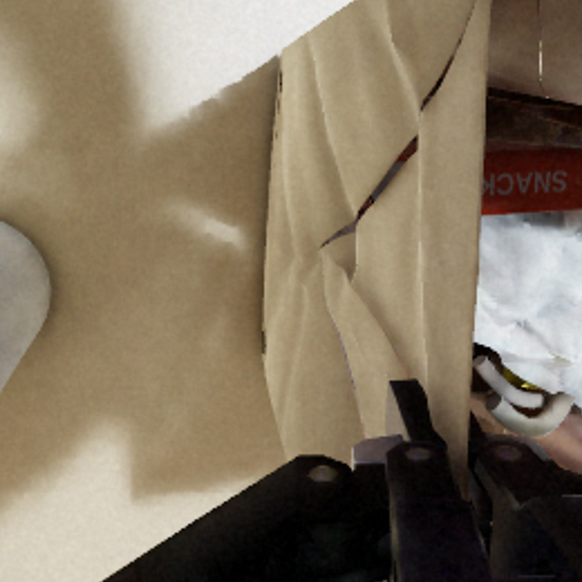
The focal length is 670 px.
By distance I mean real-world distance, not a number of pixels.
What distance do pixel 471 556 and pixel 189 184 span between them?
410 millimetres

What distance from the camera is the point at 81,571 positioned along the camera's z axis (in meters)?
0.530

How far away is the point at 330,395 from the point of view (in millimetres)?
302

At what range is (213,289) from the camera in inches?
19.33

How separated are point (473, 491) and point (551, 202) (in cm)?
17.8

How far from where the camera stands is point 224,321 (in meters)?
0.498

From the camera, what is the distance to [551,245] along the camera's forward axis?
0.931ft

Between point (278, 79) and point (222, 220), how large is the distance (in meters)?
0.104

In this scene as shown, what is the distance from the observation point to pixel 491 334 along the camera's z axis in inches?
11.36

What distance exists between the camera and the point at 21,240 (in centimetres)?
45.0

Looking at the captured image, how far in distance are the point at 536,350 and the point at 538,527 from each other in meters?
0.198

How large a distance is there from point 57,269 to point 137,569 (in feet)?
1.332

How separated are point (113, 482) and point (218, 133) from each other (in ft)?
0.895

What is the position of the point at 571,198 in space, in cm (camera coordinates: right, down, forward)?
(11.7, -3.9, 27.1)

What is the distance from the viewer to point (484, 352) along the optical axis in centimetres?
41.4

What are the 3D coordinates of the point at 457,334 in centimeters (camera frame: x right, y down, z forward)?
(3.1, 0.8, 12.1)

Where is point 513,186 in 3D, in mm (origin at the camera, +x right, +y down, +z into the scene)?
(90, -42, 266)

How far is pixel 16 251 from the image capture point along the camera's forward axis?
427mm
